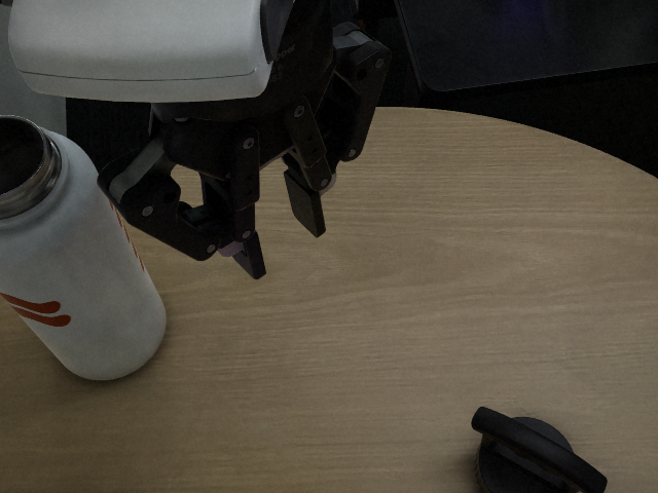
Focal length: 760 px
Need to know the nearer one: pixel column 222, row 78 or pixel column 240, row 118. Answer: Pixel column 222, row 78
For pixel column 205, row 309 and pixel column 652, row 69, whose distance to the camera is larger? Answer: Pixel column 652, row 69
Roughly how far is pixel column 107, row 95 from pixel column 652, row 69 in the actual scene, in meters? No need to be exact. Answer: 0.67 metres
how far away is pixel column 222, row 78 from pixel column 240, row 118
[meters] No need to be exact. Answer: 0.08 metres
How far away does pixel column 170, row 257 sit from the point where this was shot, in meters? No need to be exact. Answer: 0.64 metres
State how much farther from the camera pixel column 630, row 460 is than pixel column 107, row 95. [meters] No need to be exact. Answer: 0.36 metres
